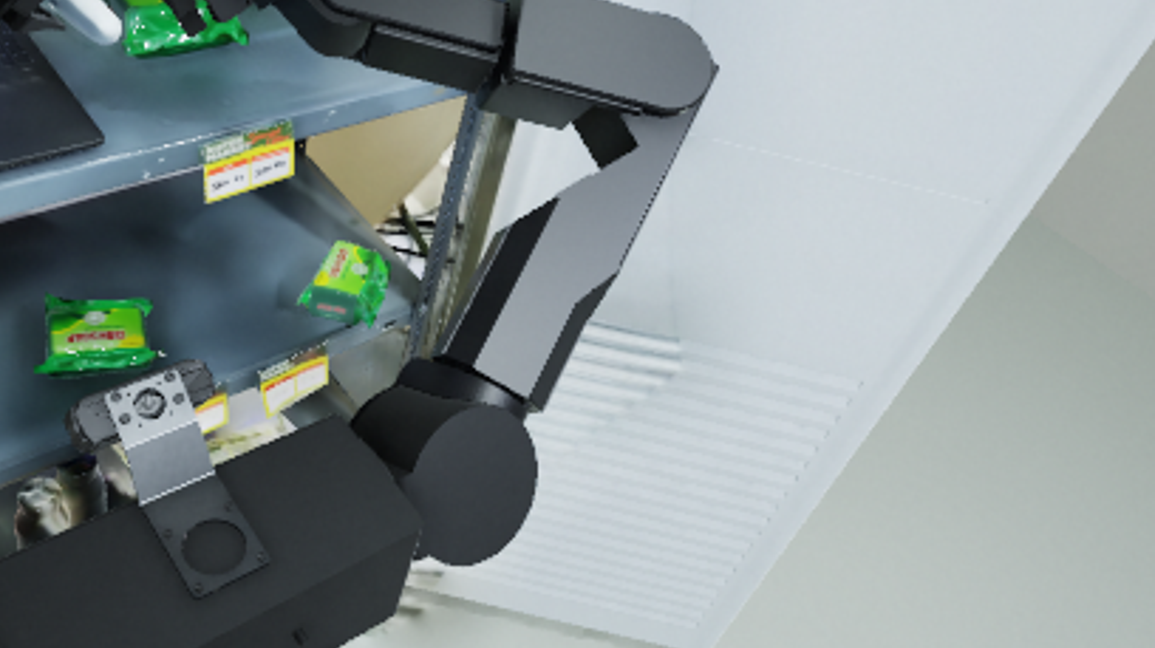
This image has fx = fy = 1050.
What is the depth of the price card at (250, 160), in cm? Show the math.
Actual size ≈ 9.8 cm
Opposite edges: (204, 175), (293, 148)
Size in the image = √((293 − 204)² + (175 − 148)²) = 93 px
Distance from the camera = focal length × actual size / size in the image = 1050 × 9.8 / 93 = 110.6 cm
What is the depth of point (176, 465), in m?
0.68
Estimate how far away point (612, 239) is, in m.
0.82
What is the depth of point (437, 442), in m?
0.75
